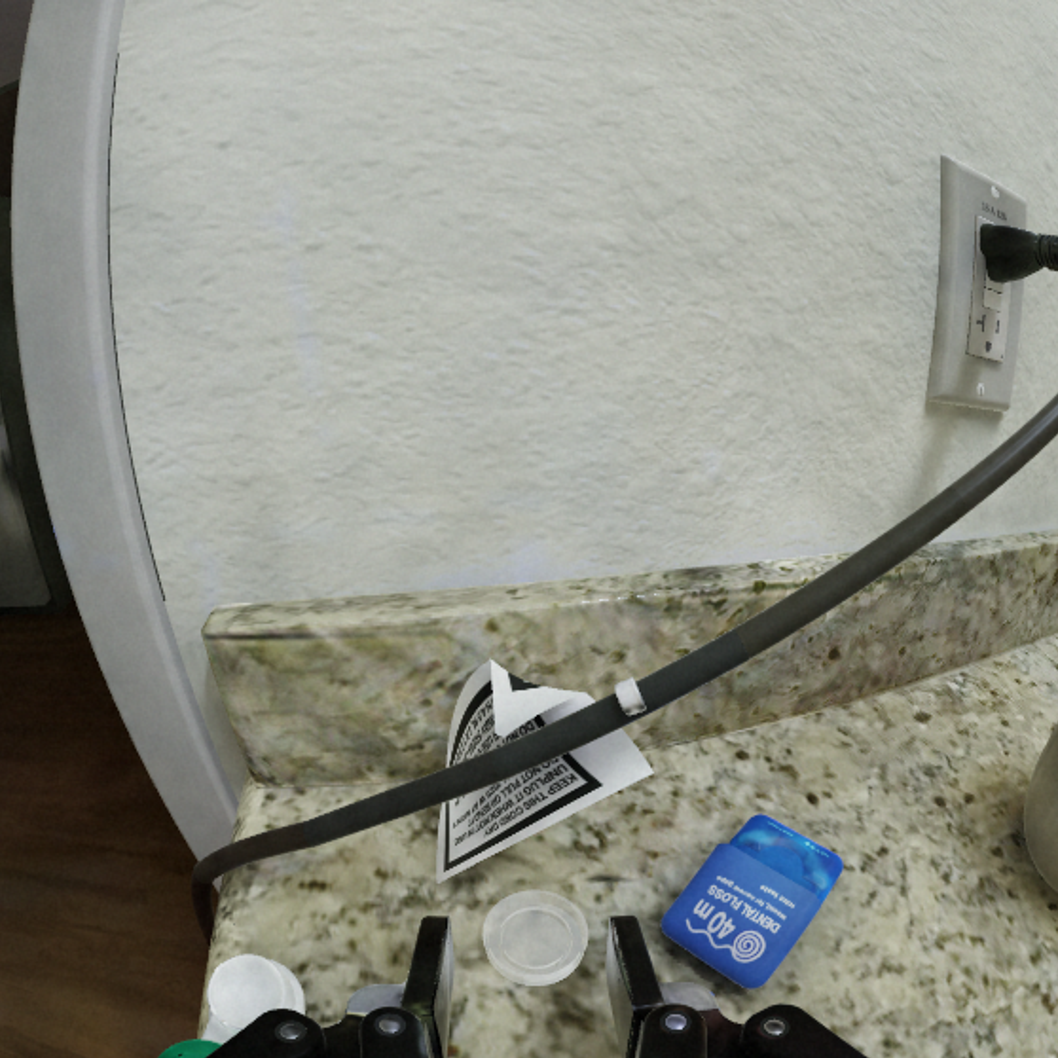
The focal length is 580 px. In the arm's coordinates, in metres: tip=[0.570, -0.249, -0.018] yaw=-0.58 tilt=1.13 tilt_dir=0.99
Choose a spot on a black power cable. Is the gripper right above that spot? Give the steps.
Black power cable: at (438, 787)
Going straight down, the gripper lands at: (529, 978)
Gap right in the image ≈ -0.023 m
Gap up in the image ≈ 0.023 m
Image right, in the arm's axes = (cos(yaw), sin(yaw)) = (cos(-0.58), sin(-0.58)) = (0.836, -0.548)
Image up, in the arm's axes = (-sin(yaw), cos(yaw)) = (0.548, 0.836)
Move = gap right · image right + gap up · image up = -0.023 · (0.836, -0.548) + 0.023 · (0.548, 0.836) = (-0.007, 0.032) m
Goal = tip + move = (0.570, -0.249) + (-0.007, 0.032) = (0.563, -0.217) m
Distance to move = √((-0.007)² + 0.032²) = 0.033 m
Lined up (within 0.02 m)? 0.033 ≥ 0.02, so no
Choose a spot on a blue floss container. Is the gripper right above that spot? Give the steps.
Blue floss container: at (744, 935)
Going straight down, the gripper lands at: (529, 978)
Gap right in the image ≈ 0.062 m
Gap up in the image ≈ 0.001 m
Image right, in the arm's axes = (cos(yaw), sin(yaw)) = (cos(-0.58), sin(-0.58)) = (0.836, -0.548)
Image up, in the arm's axes = (-sin(yaw), cos(yaw)) = (0.548, 0.836)
Move = gap right · image right + gap up · image up = 0.062 · (0.836, -0.548) + 0.001 · (0.548, 0.836) = (0.052, -0.033) m
Goal = tip + move = (0.570, -0.249) + (0.052, -0.033) = (0.622, -0.282) m
Distance to move = √(0.052² + (-0.033)²) = 0.062 m
Lined up (within 0.02 m)? 0.062 ≥ 0.02, so no
